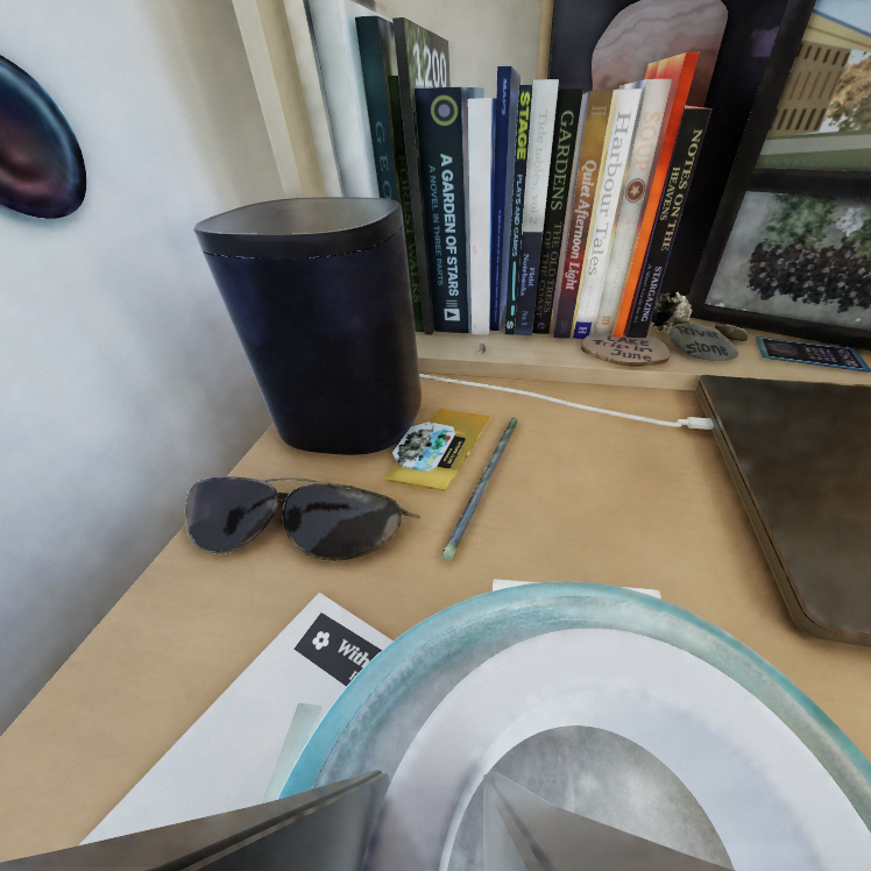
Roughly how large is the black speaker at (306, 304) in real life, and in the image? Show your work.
Actual span ≈ 18.6 cm
Opposite edges: (295, 198), (323, 452)
Span in the image = √((323 - 295)² + (452 - 198)²) = 256 px
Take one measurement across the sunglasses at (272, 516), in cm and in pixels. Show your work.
Actual span ≈ 14.4 cm
Opposite edges: (185, 511), (400, 524)
Span in the image = √((400 - 185)² + (524 - 511)²) = 215 px
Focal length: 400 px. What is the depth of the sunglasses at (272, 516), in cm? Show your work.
Depth = focal length · actual span / span in the image = 400 · 14.4 / 215 = 26.8 cm
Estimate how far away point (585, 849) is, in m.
0.03
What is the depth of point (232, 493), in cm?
26.5
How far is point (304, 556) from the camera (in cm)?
25.4
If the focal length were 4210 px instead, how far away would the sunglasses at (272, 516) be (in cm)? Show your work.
Depth = focal length · actual span / span in the image = 4210 · 14.4 / 215 = 282.0 cm
